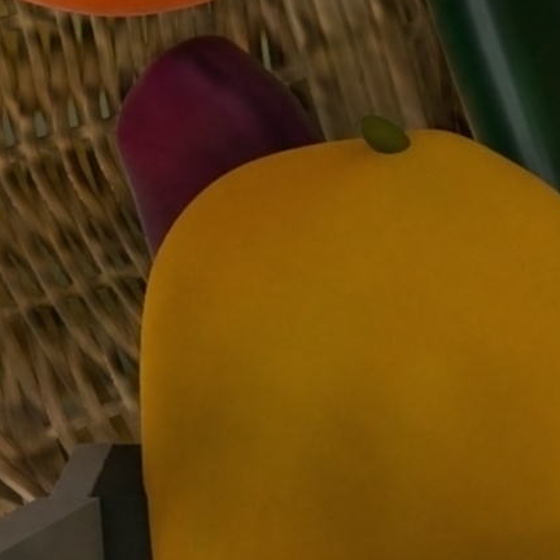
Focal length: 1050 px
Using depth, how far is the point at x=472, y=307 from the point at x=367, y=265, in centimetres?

Roughly 1.2 cm

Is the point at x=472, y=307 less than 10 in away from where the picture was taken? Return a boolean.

True

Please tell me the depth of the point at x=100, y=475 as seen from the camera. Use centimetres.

Roughly 13.9 cm

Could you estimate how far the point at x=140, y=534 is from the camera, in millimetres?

Roughly 136 mm

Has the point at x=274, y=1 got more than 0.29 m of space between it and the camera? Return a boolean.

False

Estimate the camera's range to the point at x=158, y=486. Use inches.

Roughly 5.1 in

